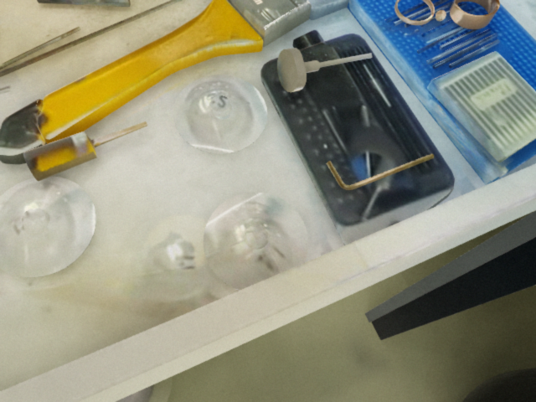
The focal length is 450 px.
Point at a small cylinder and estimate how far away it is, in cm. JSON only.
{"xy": [63, 157], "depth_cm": 21.2}
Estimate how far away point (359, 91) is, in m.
0.248
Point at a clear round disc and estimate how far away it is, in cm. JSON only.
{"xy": [213, 119], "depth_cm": 23.5}
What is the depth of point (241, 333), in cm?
18.4
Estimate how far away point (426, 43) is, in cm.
25.7
